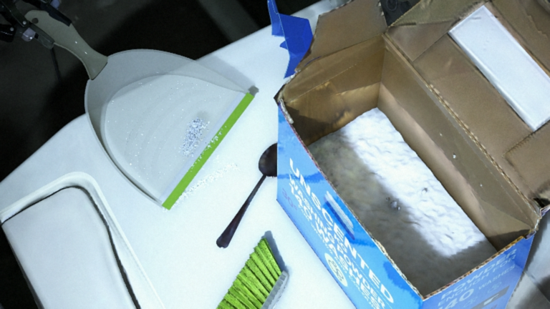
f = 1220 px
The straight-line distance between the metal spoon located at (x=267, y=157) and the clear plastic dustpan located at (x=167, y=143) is 14 cm.
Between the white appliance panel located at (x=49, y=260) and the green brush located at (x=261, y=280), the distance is 31 cm.
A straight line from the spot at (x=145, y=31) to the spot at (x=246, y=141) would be 122 cm long.
